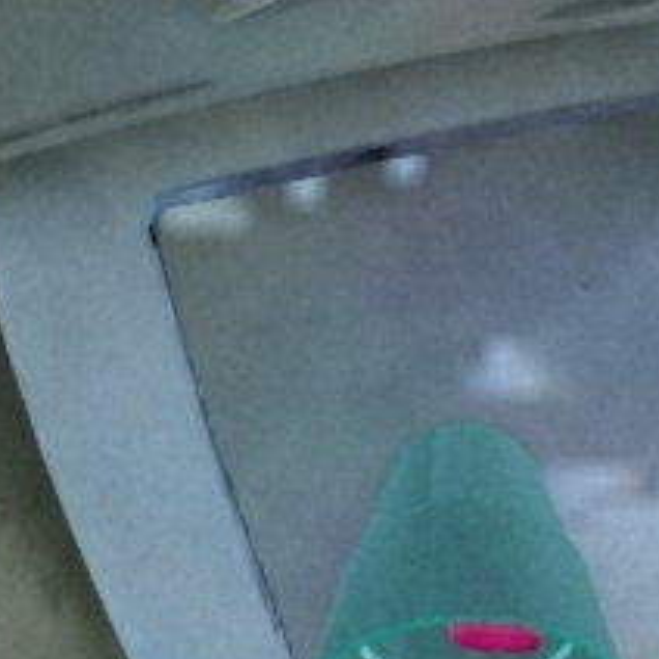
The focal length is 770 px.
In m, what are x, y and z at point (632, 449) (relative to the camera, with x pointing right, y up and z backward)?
(0.120, -0.050, -0.291)

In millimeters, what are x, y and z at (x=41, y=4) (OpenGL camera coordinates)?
(-77, 81, -178)

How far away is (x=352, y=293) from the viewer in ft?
0.96

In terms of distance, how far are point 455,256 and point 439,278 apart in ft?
0.03

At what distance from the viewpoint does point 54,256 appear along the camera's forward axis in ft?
1.02

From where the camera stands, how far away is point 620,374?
28.4cm

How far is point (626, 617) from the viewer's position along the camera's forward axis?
1.029 feet

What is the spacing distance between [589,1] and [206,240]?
0.17 m

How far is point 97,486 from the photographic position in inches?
13.30

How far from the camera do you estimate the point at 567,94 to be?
260 mm

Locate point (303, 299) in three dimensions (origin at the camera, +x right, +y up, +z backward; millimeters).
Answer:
(-10, 11, -297)

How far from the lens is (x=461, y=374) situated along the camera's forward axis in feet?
0.96

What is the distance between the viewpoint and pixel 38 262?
31.2 centimetres

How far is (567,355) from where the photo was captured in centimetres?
28.5
